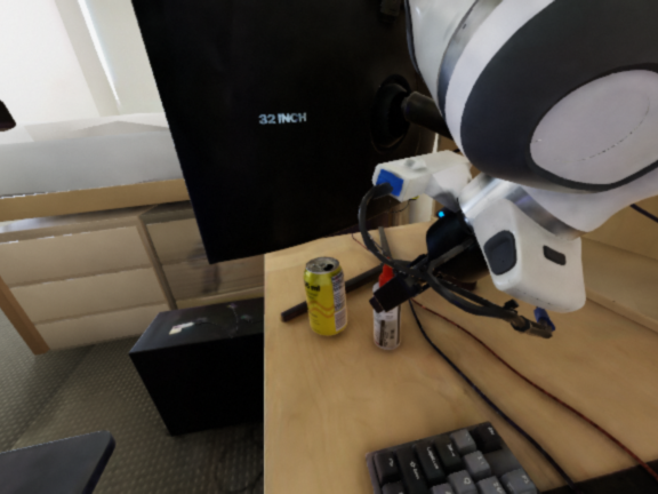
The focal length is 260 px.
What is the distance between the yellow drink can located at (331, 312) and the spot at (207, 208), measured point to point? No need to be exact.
25 centimetres
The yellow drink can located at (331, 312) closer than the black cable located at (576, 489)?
No
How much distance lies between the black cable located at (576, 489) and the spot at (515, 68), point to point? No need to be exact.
34 centimetres
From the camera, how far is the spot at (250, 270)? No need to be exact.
158 centimetres
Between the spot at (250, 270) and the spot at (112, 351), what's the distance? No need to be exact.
94 centimetres
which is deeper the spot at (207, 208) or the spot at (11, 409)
The spot at (11, 409)
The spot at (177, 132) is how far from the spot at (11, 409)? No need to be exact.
183 centimetres
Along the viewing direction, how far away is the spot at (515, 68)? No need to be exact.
11 centimetres
